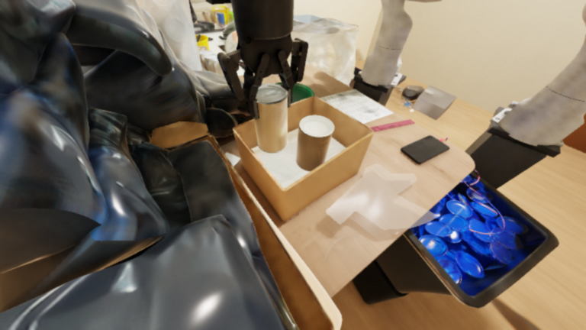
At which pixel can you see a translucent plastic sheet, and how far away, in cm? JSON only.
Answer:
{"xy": [362, 199], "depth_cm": 38.2}

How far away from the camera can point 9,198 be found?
0.098 meters

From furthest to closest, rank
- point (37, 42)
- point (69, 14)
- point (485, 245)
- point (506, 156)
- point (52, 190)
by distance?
point (506, 156)
point (485, 245)
point (69, 14)
point (37, 42)
point (52, 190)

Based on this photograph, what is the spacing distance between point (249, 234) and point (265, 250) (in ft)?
0.379

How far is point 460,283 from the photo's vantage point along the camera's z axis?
18.32 inches

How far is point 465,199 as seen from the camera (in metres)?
0.640

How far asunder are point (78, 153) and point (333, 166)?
0.323 m

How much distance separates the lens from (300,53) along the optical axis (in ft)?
0.919

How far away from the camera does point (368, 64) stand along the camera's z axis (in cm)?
80.5

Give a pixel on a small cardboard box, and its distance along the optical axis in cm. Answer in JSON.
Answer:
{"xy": [348, 160], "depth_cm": 38.4}

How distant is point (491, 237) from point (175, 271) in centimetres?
75.4

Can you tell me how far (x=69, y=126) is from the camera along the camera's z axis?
0.153 meters

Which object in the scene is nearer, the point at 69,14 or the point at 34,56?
the point at 34,56

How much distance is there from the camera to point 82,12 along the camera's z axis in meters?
0.206

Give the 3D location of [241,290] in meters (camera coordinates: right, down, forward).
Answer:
(-0.043, 0.105, 0.151)

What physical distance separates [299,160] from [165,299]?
0.960ft

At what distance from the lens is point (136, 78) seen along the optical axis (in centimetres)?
30.4

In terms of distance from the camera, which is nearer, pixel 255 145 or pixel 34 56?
pixel 34 56

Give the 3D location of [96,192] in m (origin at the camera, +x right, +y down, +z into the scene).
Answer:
(-0.151, 0.021, 0.139)
